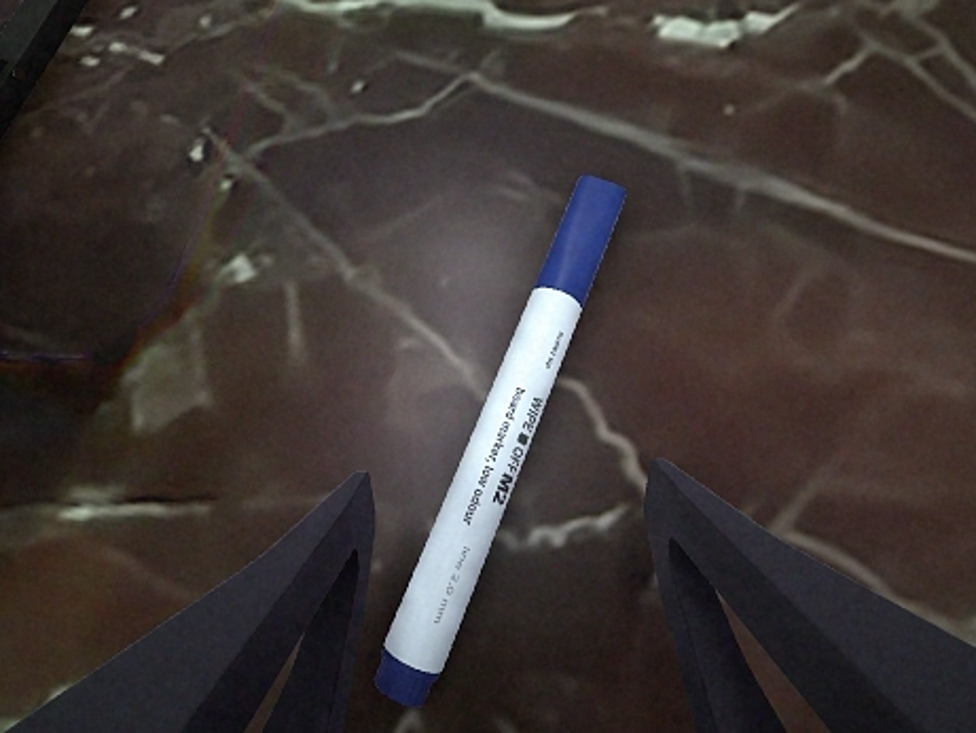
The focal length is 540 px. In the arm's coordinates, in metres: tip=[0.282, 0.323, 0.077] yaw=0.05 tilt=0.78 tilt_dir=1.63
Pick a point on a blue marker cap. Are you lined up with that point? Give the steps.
Blue marker cap: at (566, 255)
Spot straight below the gripper: (505, 491)
Offset right in the image: about 0.019 m
Offset up in the image: about 0.065 m
Image right, in the arm's axes = (cos(yaw), sin(yaw)) = (cos(0.05), sin(0.05)) = (0.999, 0.050)
Image up, in the arm's axes = (-sin(yaw), cos(yaw)) = (-0.050, 0.999)
Move = offset right * image right + offset up * image up = 0.019 * (0.999, 0.050) + 0.065 * (-0.050, 0.999) = (0.016, 0.066) m
Goal = tip + move = (0.282, 0.323) + (0.016, 0.066) = (0.298, 0.389) m
Length of the move = sqrt(0.016^2 + 0.066^2) = 0.068 m
Lined up (within 0.02 m)? 0.068 >= 0.02, so no
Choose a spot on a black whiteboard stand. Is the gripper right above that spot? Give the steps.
Black whiteboard stand: at (37, 39)
Spot straight below the gripper: (505, 491)
Offset right in the image: about -0.165 m
Offset up in the image: about 0.157 m
Image right, in the arm's axes = (cos(yaw), sin(yaw)) = (cos(0.05), sin(0.05)) = (0.999, 0.050)
Image up, in the arm's axes = (-sin(yaw), cos(yaw)) = (-0.050, 0.999)
Move = offset right * image right + offset up * image up = -0.165 * (0.999, 0.050) + 0.157 * (-0.050, 0.999) = (-0.173, 0.149) m
Goal = tip + move = (0.282, 0.323) + (-0.173, 0.149) = (0.109, 0.472) m
Length of the move = sqrt((-0.173)^2 + 0.149^2) = 0.228 m
Lined up (within 0.02 m)? 0.228 >= 0.02, so no
